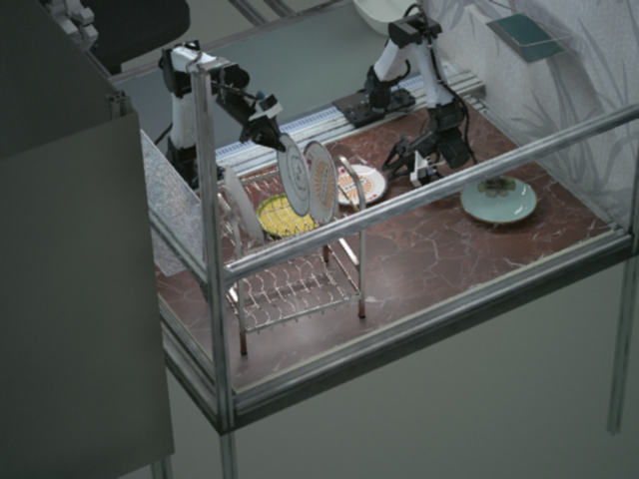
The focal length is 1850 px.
estimated depth of the white plate at pixel (292, 175):
4.4 m
camera-to-light green plate at pixel (499, 198) distance:
4.8 m
the point at (29, 260) or the clear container at pixel (541, 16) farther away:
The clear container at pixel (541, 16)
the point at (509, 201) or the point at (151, 423) in front:
The point at (151, 423)
the mesh basket at pixel (188, 188) z distance from camera:
4.3 m
the point at (19, 142) range from camera:
4.5 m
the point at (201, 239) z-depth:
4.3 m
camera range to the point at (10, 34):
4.2 m
